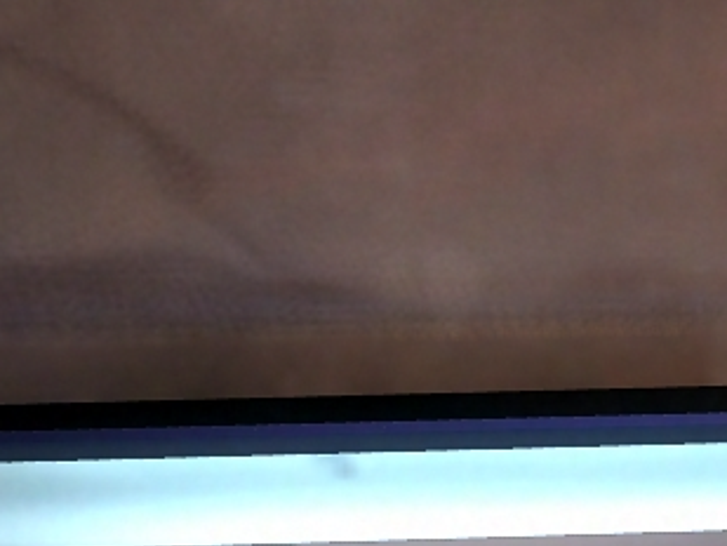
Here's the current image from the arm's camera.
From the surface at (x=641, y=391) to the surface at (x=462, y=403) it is seven centimetres.
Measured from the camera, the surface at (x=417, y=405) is forty-five centimetres away.
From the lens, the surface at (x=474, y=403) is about forty-five centimetres away.
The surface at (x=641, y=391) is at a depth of forty-five centimetres.
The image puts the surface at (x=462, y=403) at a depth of forty-five centimetres.
